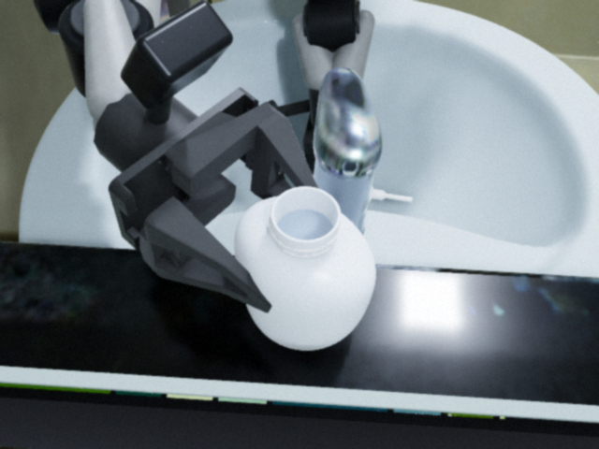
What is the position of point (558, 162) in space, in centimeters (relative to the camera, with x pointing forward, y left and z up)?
(56.9, -27.0, 6.5)

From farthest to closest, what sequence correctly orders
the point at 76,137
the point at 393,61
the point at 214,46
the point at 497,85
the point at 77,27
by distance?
the point at 393,61
the point at 497,85
the point at 76,137
the point at 77,27
the point at 214,46

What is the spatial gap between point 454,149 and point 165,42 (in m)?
0.511

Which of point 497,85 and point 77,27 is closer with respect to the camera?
point 77,27

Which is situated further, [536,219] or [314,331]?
[536,219]

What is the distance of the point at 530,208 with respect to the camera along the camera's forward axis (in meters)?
0.576

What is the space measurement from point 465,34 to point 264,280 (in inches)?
19.79

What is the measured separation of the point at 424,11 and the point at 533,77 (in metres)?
0.161

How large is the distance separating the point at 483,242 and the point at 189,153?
0.962 feet

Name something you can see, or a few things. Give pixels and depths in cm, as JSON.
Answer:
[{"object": "white soap bottle", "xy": [313, 246], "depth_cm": 26.2}, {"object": "white pump", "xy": [375, 193], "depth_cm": 66.3}]

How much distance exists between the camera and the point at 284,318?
292 mm

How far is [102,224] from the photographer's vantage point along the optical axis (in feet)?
1.552

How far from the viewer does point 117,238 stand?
1.523ft

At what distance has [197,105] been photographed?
0.666 metres

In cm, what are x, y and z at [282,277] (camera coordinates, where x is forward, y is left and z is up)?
(27.3, 0.9, -2.6)

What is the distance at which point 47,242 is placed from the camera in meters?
0.458

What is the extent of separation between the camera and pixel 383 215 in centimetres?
49.6

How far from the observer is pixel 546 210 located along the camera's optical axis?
555 mm
